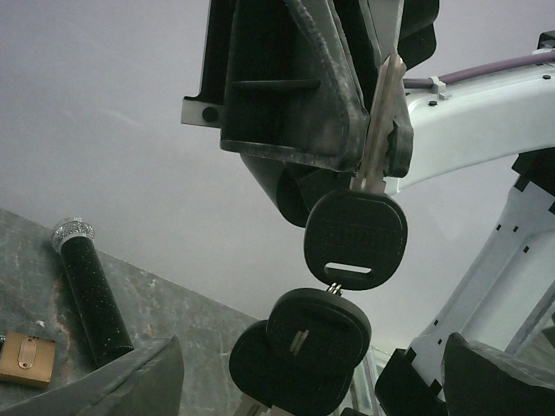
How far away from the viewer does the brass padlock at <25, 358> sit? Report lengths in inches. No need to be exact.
21 in or so.
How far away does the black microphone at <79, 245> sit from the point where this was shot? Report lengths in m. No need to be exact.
0.69 m.
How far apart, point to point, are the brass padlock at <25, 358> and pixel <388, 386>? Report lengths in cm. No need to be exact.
That's roughly 33 cm.
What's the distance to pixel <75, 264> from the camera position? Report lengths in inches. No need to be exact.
It's about 26 in away.
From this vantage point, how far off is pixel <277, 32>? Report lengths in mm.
It's 208 mm away.
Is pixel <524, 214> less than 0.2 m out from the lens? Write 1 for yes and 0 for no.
0
